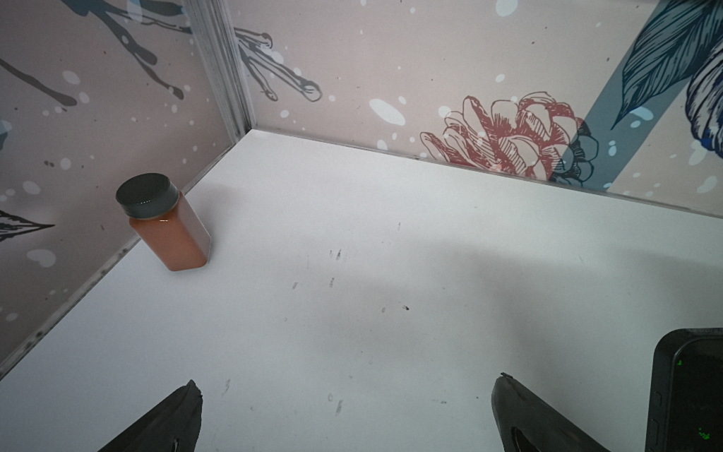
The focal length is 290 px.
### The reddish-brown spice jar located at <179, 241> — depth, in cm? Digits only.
28.0

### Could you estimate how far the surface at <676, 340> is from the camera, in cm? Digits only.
12.0

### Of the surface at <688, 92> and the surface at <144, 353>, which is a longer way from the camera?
surface at <688, 92>

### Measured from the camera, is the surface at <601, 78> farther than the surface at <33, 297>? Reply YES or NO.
YES

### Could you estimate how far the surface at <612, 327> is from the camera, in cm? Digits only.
29.1

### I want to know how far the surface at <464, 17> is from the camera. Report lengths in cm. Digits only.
35.6

